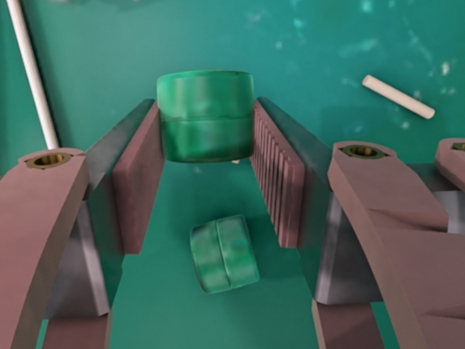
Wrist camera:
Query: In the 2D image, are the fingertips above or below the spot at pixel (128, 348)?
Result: above
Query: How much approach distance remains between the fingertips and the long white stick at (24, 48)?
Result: ~49 millimetres
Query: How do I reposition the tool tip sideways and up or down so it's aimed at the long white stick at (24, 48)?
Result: left: 83 millimetres / up: 24 millimetres
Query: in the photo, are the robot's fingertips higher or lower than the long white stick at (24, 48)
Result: lower
